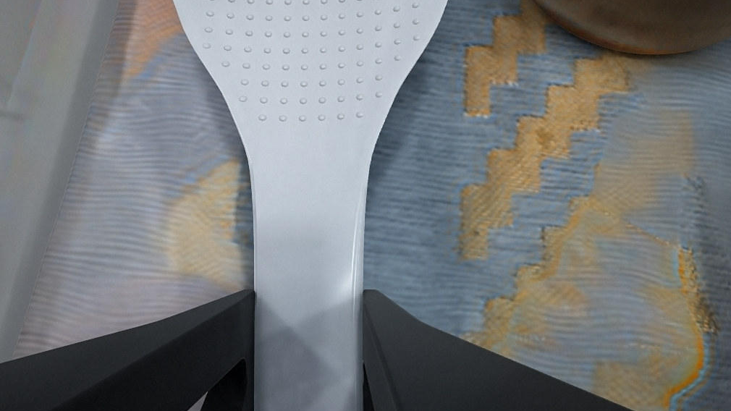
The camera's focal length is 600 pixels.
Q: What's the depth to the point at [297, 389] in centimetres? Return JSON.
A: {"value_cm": 10.4}
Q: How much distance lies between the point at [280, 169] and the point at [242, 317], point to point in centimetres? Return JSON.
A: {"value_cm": 3.1}
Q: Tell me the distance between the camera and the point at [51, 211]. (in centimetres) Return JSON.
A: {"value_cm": 20.6}
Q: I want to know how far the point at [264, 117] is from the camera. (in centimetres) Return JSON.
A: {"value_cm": 11.8}
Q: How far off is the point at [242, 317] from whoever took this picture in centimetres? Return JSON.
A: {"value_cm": 9.8}
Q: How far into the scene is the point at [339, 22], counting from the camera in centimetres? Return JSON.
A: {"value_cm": 12.6}
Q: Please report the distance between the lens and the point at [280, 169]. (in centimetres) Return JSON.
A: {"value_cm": 11.5}
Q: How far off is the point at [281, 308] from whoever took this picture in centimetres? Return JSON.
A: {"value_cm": 10.7}
